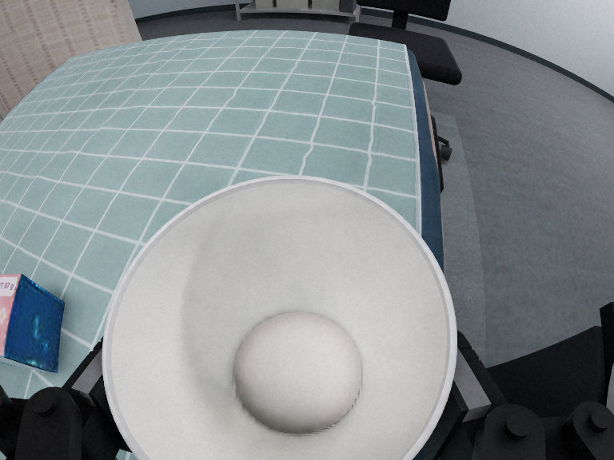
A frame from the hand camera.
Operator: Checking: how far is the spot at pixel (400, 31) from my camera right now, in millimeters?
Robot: 1076 millimeters
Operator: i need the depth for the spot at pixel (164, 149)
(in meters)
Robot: 0.233 meters
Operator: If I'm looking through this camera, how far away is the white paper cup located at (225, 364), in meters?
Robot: 0.107 meters
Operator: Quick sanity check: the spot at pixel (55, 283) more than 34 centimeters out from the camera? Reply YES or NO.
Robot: NO
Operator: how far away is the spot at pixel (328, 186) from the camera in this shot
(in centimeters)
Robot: 7.0 centimeters
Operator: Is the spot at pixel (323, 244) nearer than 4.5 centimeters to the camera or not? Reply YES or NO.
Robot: NO
